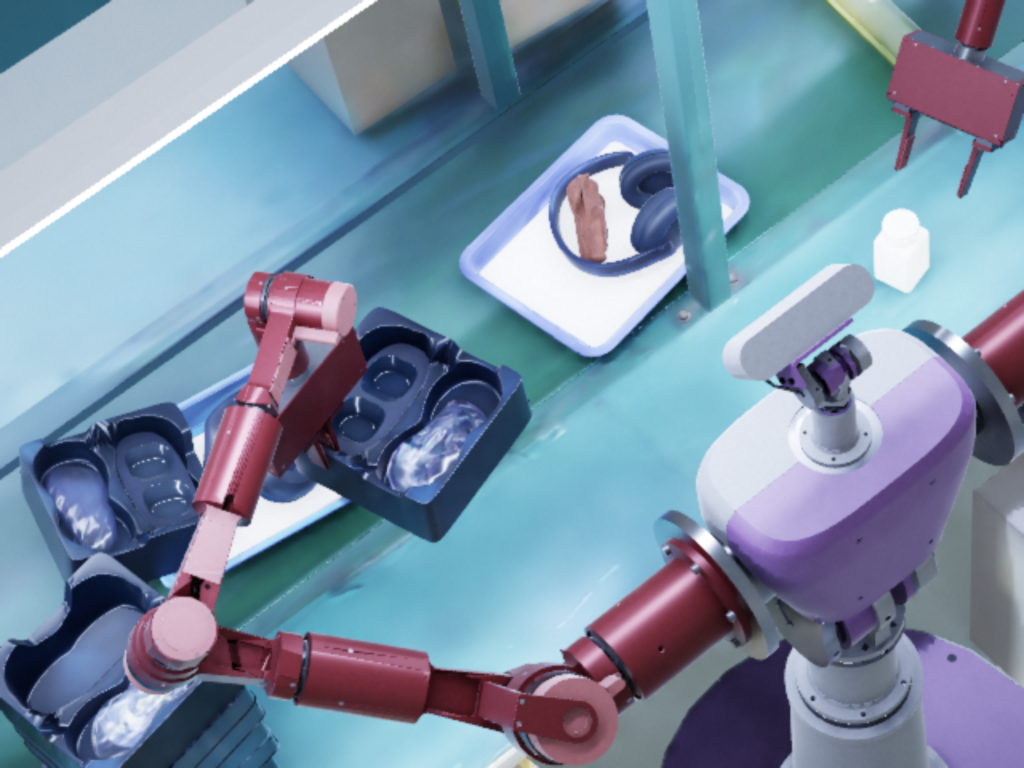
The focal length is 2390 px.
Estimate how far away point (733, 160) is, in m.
3.21
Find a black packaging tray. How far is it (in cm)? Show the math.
Pixel: (479, 376)
Edges: (373, 513), (457, 344)
Span in the image = √((457 - 373)² + (513 - 344)²) = 189 px
Real span ≈ 21.2 cm
Depth = focal length × real span / span in the image = 2390 × 21.2 / 189 = 268.1 cm
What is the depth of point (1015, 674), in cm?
353.1
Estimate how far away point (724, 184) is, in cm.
314.6
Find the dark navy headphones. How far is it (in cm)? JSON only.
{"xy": [648, 184], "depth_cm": 315.8}
